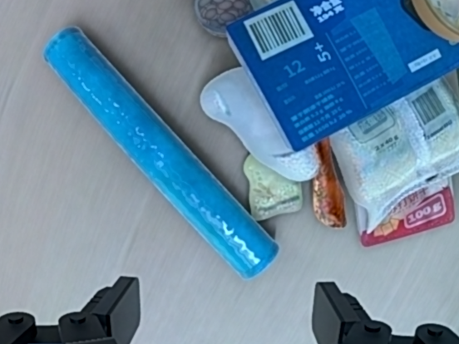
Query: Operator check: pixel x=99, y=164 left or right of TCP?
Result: left
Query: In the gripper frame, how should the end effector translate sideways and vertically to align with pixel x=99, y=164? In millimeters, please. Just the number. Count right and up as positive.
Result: [-132, 36]
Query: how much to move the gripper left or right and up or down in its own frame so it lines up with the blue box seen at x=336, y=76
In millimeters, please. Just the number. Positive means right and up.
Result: [74, 107]
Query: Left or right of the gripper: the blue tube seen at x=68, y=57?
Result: left
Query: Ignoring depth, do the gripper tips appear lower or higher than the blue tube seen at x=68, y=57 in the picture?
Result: Lower
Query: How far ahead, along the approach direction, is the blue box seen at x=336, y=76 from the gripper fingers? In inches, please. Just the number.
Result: 4.7
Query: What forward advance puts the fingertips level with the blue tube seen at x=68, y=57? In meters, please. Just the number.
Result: 0.183
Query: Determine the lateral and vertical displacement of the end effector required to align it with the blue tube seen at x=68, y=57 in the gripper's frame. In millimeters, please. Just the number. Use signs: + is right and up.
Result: [-147, 137]
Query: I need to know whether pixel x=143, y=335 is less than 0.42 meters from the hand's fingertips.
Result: Yep
